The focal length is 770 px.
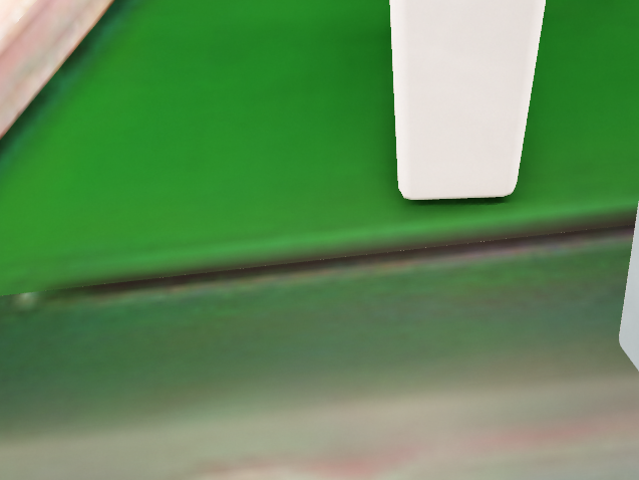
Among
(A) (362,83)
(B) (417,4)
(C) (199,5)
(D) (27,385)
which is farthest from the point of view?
(C) (199,5)

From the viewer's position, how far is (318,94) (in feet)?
0.658

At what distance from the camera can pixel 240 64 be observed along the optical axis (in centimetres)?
21.0

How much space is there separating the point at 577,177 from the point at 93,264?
11.4 centimetres

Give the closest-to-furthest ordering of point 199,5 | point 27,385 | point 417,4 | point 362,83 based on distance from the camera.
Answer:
point 417,4
point 27,385
point 362,83
point 199,5

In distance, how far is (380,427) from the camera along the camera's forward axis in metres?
0.144

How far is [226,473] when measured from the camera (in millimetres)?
143

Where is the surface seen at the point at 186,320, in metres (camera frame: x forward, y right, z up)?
(0.164, -0.029, -0.017)

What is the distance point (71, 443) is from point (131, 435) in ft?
0.039

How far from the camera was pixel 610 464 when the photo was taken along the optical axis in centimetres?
13.7

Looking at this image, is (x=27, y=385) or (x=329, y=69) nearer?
(x=27, y=385)

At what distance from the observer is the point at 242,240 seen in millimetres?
177

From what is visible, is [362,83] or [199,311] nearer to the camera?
[199,311]

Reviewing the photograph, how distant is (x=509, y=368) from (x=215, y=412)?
5.7 cm

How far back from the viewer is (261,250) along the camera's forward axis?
0.175 m

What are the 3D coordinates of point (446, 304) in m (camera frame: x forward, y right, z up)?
(0.159, 0.026, -0.013)

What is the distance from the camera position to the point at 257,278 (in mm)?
169

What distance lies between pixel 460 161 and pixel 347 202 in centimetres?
3.0

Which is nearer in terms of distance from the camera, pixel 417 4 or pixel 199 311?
pixel 417 4

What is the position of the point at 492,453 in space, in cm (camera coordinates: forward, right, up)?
(14.0, 3.1, -3.9)

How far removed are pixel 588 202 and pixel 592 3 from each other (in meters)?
0.067

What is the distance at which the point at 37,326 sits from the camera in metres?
0.168

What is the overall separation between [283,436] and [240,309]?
0.031 m
